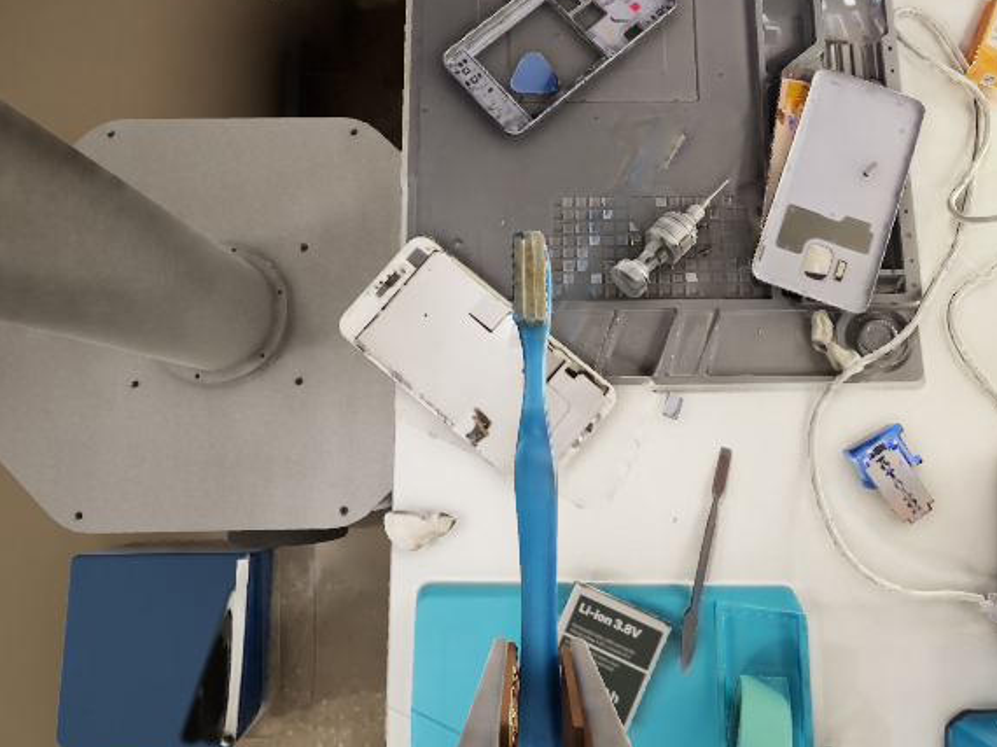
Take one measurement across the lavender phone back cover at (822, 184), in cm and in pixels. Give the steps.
Real span ≈ 7.1 cm
Opposite edges: (782, 171), (897, 209)
Apparent span = √((897 − 782)² + (209 − 171)²) = 121 px
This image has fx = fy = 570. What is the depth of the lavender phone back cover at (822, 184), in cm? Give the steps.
Distance = focal length × real span / apparent span = 570 × 7.1 / 121 = 33.4 cm
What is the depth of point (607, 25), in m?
0.367
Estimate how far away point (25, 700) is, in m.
1.046
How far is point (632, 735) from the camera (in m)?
0.310
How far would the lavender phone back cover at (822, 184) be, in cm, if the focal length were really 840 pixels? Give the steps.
Distance = focal length × real span / apparent span = 840 × 7.1 / 121 = 49.3 cm
